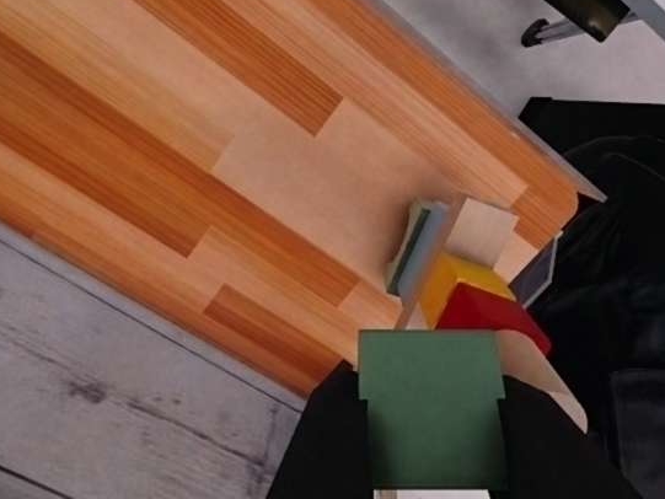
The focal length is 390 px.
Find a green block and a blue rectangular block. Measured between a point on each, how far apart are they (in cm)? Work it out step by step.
Green block: pixel (418, 220), depth: about 23.4 cm
Blue rectangular block: pixel (427, 234), depth: about 22.2 cm
Gap in the image plane: about 0.8 cm
Depth gap = 23.4 - 22.2 = 1.2 cm
Straight-line distance = sqrt(gap in the image plane^2 + depth gap^2) = sqrt(0.8^2 + 1.2^2) = 1.4 cm
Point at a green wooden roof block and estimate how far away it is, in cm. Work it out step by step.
Position in the image: (418, 412)
Edges: (367, 409), (497, 409)
Size in the image = 497 - 367 = 130 px
Real size: about 2.5 cm
Depth = focal length * real size / size in the image = 390 * 2.5 / 130 = 7.5 cm
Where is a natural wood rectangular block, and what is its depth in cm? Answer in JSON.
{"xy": [480, 232], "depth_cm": 19.0}
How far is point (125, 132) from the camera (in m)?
0.24
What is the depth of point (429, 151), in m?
0.25
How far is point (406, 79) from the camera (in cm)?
23.9
